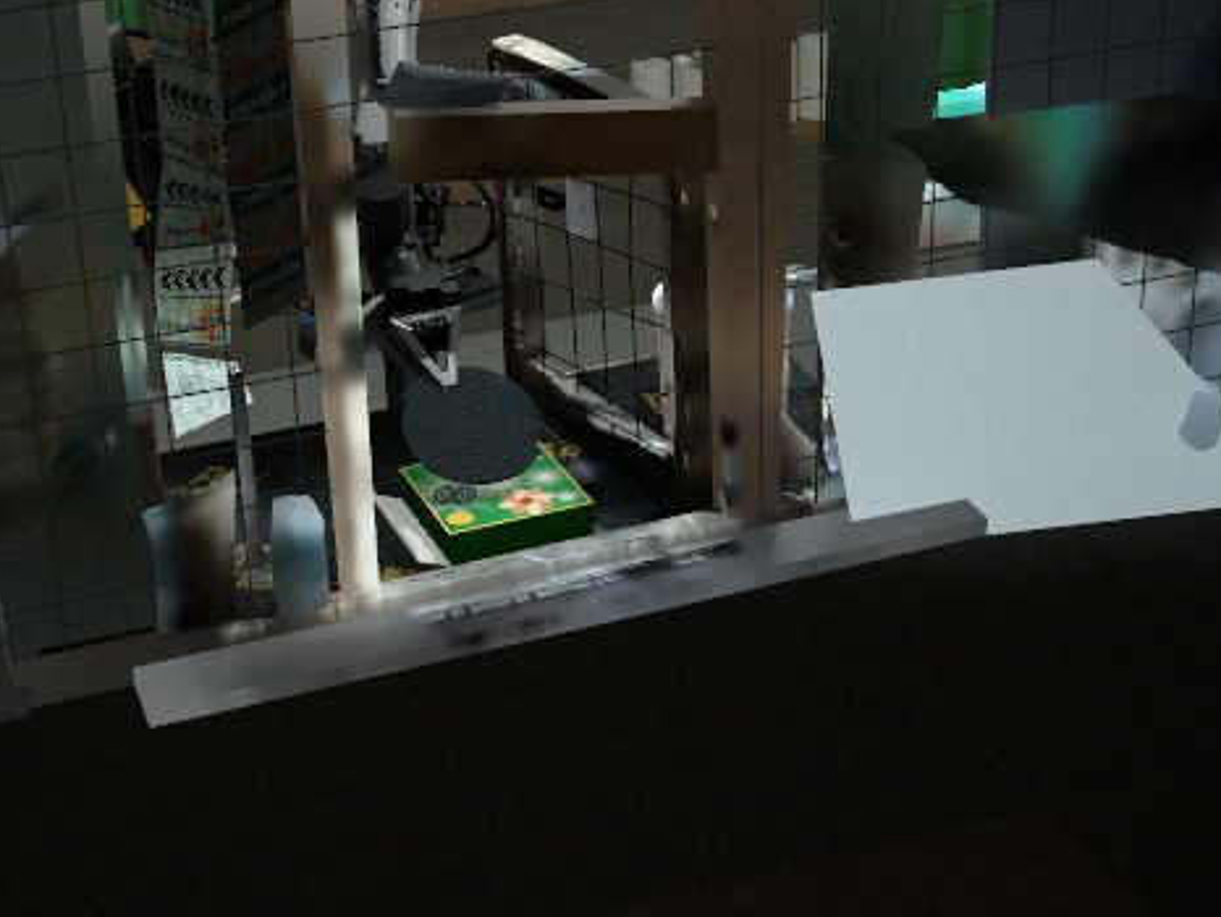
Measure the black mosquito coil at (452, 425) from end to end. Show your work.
Actual span ≈ 12.3 cm
Endpoints: (401, 425), (539, 425)
Span in pixels = 539 - 401 = 138 px
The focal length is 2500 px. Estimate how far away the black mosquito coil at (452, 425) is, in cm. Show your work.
Distance from the camera = focal length · actual span / span in pixels = 2500 · 12.3 / 138 = 222.8 cm
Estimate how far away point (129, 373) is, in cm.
198.9
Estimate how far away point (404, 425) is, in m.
2.22
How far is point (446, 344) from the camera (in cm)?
230.2
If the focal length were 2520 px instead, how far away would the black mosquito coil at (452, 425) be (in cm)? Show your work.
Distance from the camera = focal length · actual span / span in pixels = 2520 · 12.3 / 138 = 224.6 cm
